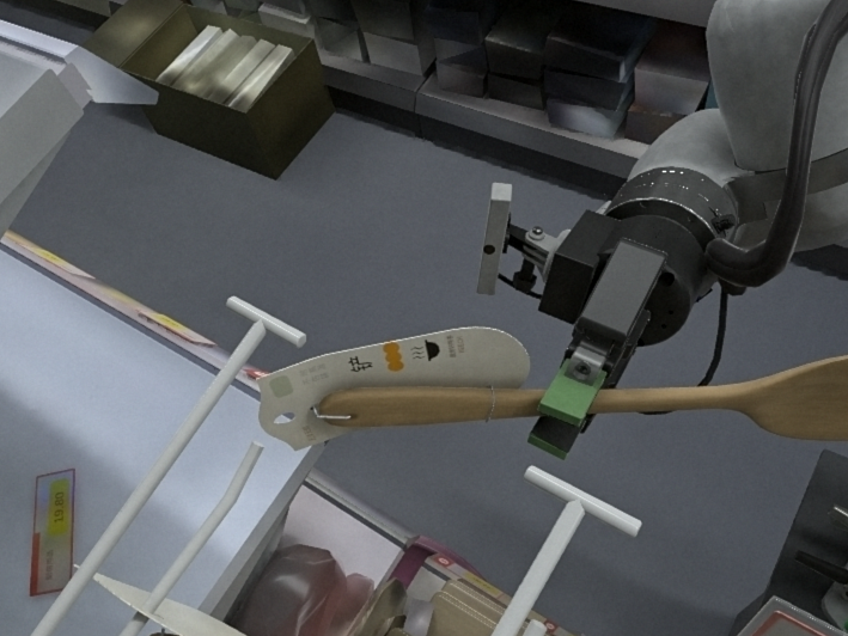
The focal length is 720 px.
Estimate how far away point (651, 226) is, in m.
0.460
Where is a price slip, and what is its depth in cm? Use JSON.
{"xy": [58, 531], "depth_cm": 57.3}
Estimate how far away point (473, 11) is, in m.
1.567
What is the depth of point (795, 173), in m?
0.377
